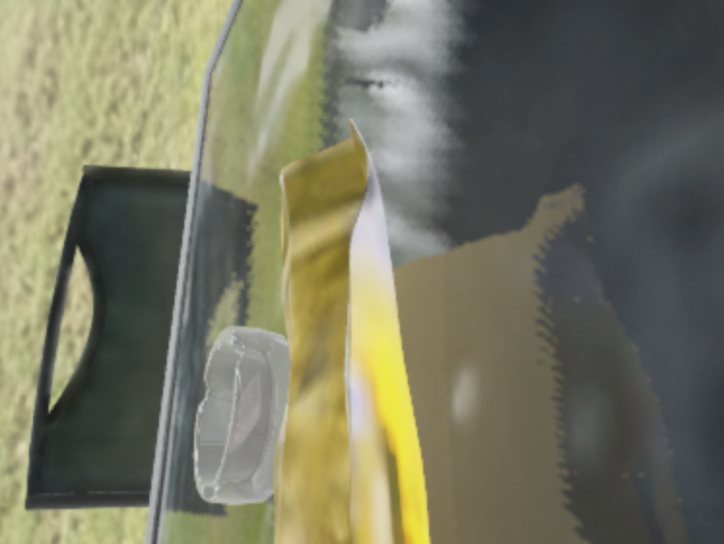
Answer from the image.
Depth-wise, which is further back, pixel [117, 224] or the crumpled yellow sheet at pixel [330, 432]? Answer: Probably pixel [117, 224].
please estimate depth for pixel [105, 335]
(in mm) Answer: Roughly 996 millimetres.
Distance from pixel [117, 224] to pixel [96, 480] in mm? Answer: Just about 360 millimetres.
